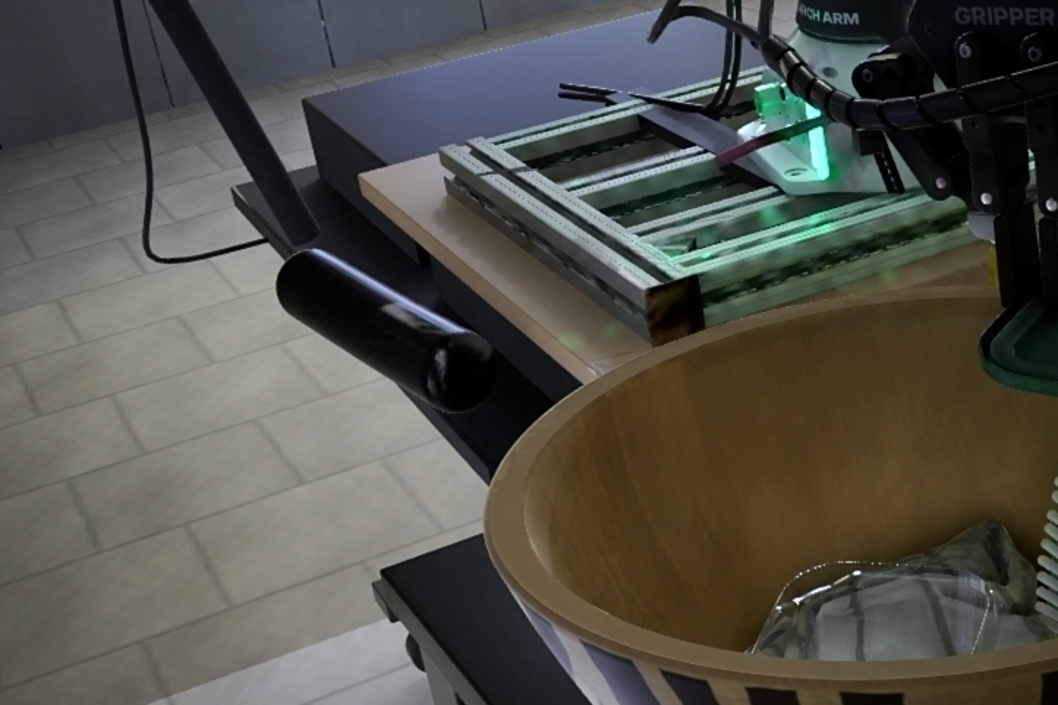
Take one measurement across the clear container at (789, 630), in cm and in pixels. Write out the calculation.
True span ≈ 8.8 cm
Edges: (772, 611), (1002, 608)
Span in pixels = sqrt((1002 - 772)^2 + (611 - 608)^2) = 230 px
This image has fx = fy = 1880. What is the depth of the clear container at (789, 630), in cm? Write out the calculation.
Depth = focal length * true span / span in pixels = 1880 * 8.8 / 230 = 71.9 cm
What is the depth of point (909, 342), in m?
0.819
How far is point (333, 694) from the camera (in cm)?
229.3
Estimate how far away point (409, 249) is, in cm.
181.7
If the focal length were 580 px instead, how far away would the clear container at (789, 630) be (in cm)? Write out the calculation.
Depth = focal length * true span / span in pixels = 580 * 8.8 / 230 = 22.2 cm
